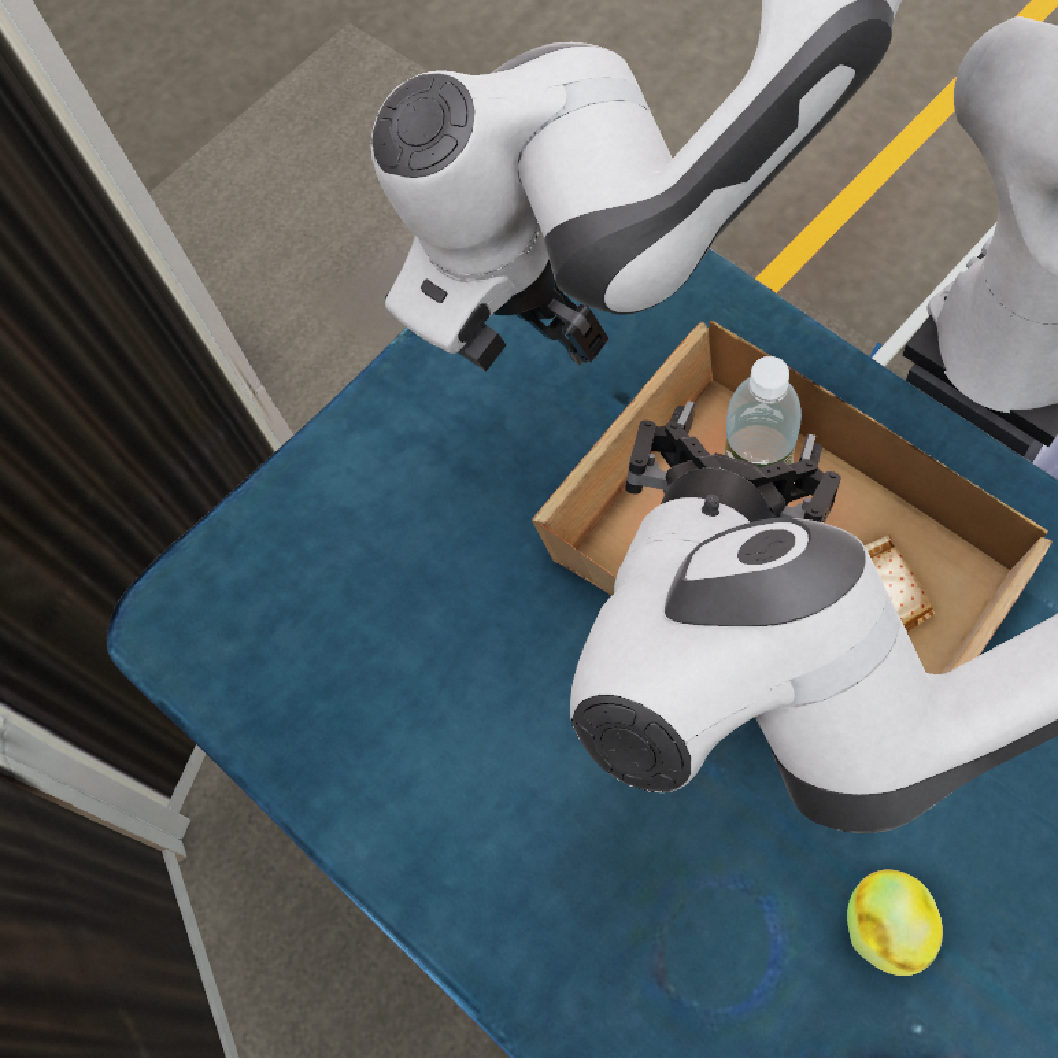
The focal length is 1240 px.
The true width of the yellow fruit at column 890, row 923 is 7.1 centimetres.
